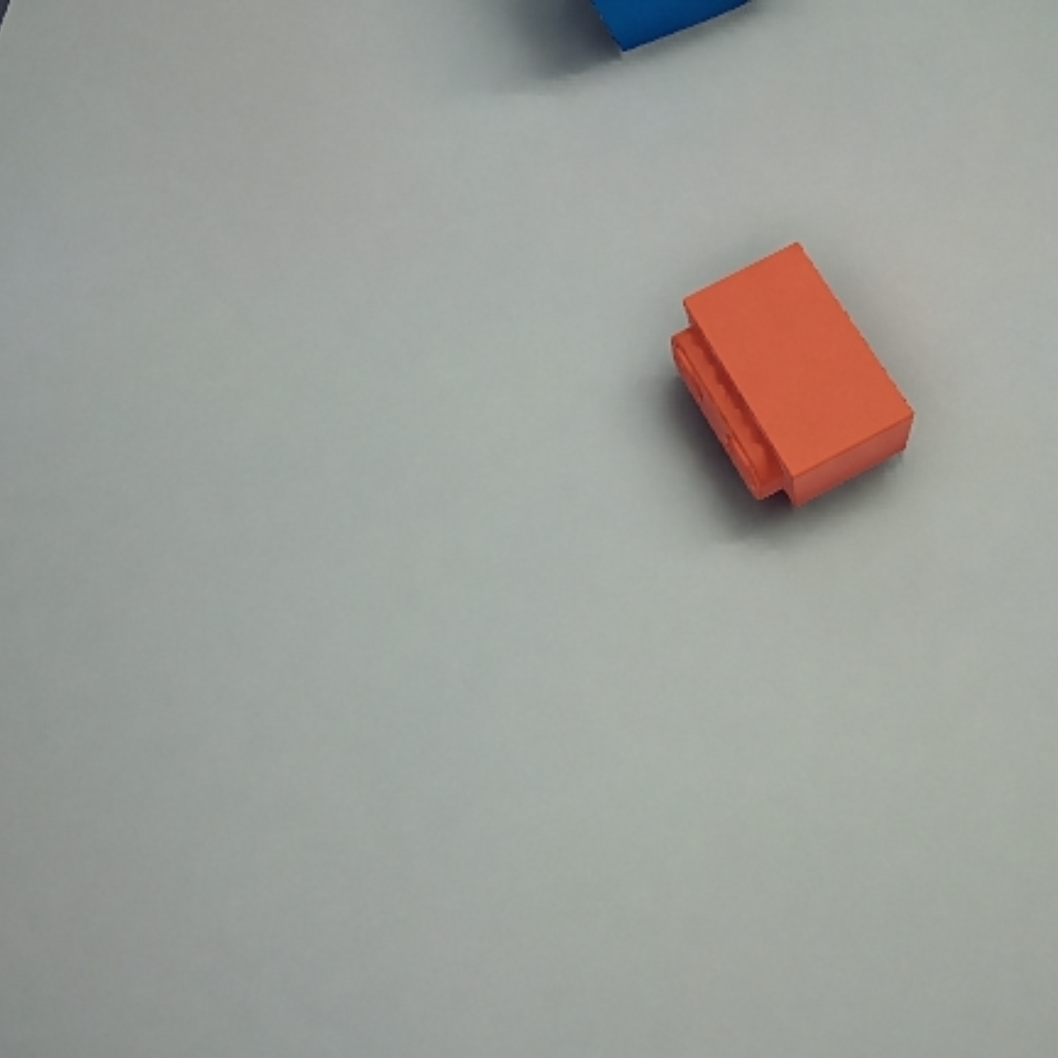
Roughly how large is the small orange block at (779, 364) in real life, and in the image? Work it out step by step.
Physical size ≈ 3.4 cm
Edges: (725, 276), (849, 479)
Apparent size = √((849 - 725)² + (479 - 276)²) = 238 px
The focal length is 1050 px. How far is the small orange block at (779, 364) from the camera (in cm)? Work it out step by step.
Distance = focal length × physical size / apparent size = 1050 × 3.4 / 238 = 15.0 cm
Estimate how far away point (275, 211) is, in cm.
17.7
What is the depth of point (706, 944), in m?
0.14
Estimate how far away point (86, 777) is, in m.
0.15
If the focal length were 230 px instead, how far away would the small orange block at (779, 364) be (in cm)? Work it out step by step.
Distance = focal length × physical size / apparent size = 230 × 3.4 / 238 = 3.3 cm
